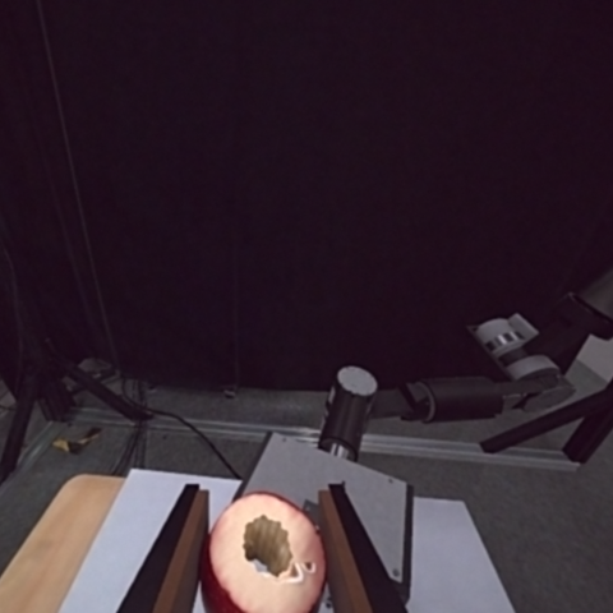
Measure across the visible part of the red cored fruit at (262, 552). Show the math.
True span ≈ 2.8 cm
Edge pixels: (204, 552), (325, 552)
Span in pixels = 325 − 204 = 121 px
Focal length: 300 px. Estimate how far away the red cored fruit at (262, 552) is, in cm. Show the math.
Depth = focal length × true span / span in pixels = 300 × 2.8 / 121 = 6.9 cm
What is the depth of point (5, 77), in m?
1.02
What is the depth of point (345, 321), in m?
1.30
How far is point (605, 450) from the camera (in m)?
1.24
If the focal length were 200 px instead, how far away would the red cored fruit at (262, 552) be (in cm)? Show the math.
Depth = focal length × true span / span in pixels = 200 × 2.8 / 121 = 4.6 cm
